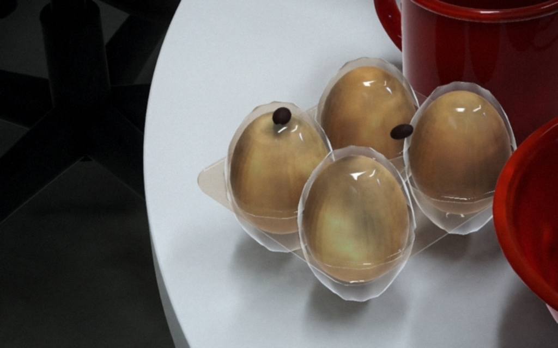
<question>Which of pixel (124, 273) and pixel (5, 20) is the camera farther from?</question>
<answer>Pixel (5, 20).</answer>
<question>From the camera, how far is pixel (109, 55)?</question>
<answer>1.96 m.</answer>
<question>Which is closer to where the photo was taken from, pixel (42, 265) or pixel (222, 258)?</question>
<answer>Pixel (222, 258).</answer>
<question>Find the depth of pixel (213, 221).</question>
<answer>0.80 m.</answer>
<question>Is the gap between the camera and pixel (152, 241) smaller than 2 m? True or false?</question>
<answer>True.</answer>
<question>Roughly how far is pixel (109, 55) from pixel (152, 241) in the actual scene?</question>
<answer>1.18 m.</answer>
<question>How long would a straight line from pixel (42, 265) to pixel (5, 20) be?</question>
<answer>0.47 m.</answer>
